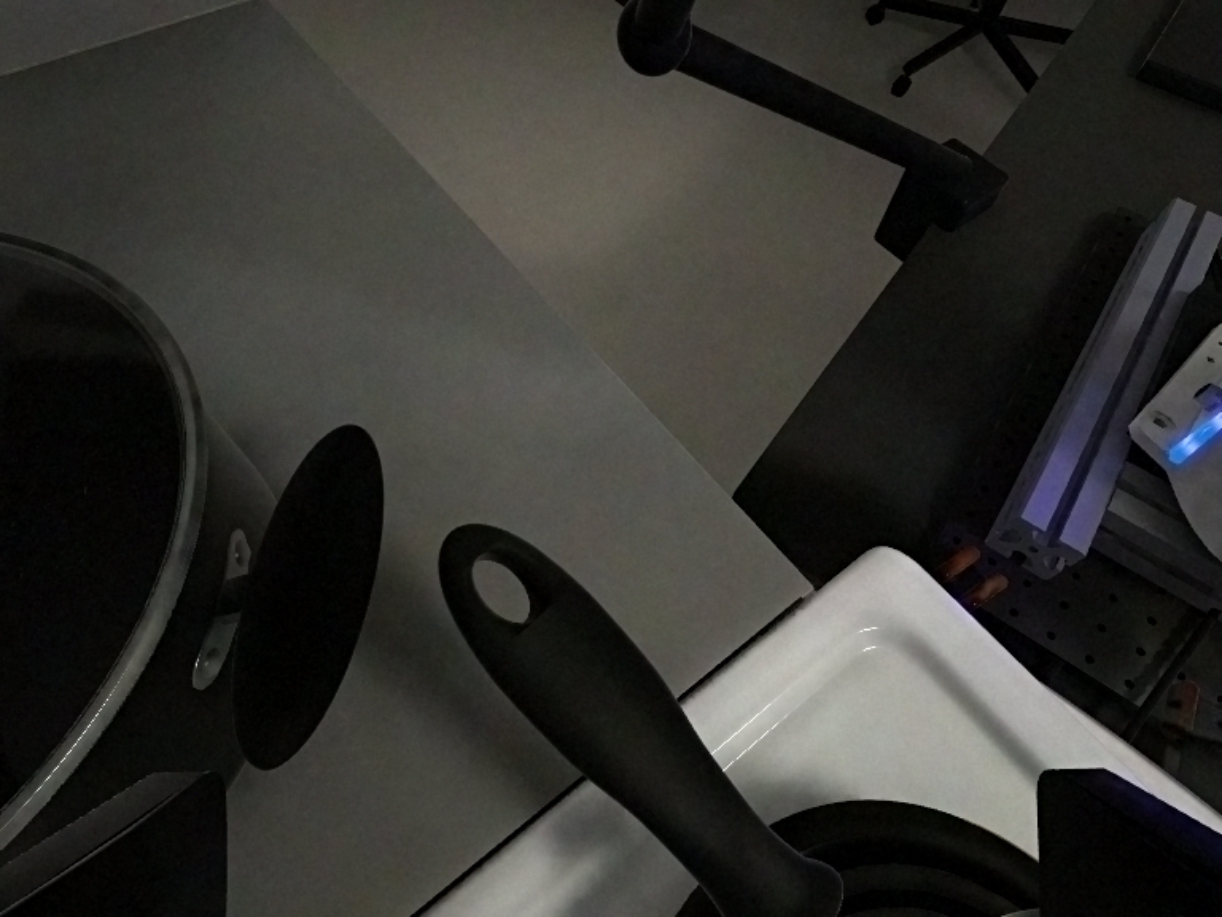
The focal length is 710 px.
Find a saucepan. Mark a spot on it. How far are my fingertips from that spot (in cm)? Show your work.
Where the fingertips would meet: pixel (629, 800), depth ≈ 9.0 cm
Saucepan: pixel (576, 643), depth ≈ 17.9 cm
Forward = object depth - fingertip depth = 17.9 - 9.0 = 8.9 cm
Right of the fingertips ≈ -1.1 cm
Down from the fingertips ≈ 0.3 cm
Distance = √(forward² + right² + down²) = √(8.9² + (-1.1)² + 0.3²) = 9.0 cm
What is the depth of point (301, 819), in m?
0.253
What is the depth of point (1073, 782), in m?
0.071
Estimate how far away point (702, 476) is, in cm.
33.0
